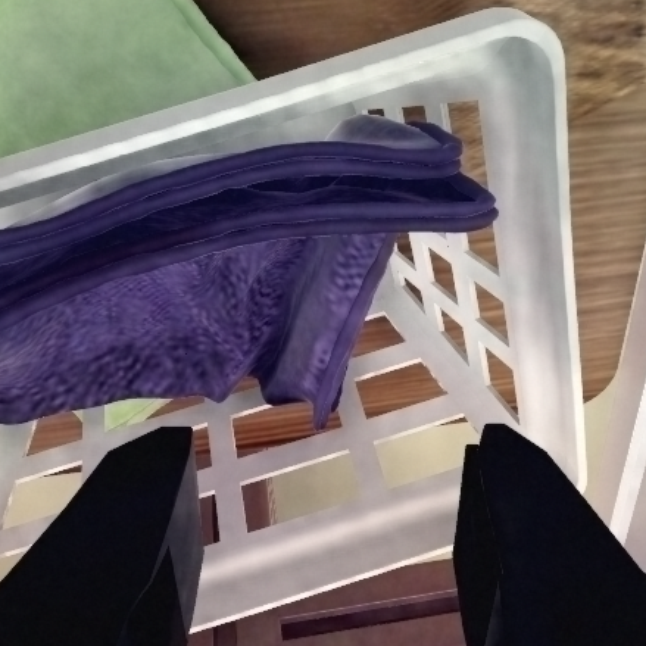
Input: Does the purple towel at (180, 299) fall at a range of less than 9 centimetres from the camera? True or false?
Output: false
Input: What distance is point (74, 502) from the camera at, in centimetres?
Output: 8.6 centimetres
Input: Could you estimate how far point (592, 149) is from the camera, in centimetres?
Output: 17.9 centimetres
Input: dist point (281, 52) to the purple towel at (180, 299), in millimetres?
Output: 60 millimetres
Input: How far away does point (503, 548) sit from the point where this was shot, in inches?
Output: 3.1 inches
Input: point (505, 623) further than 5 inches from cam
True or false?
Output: false
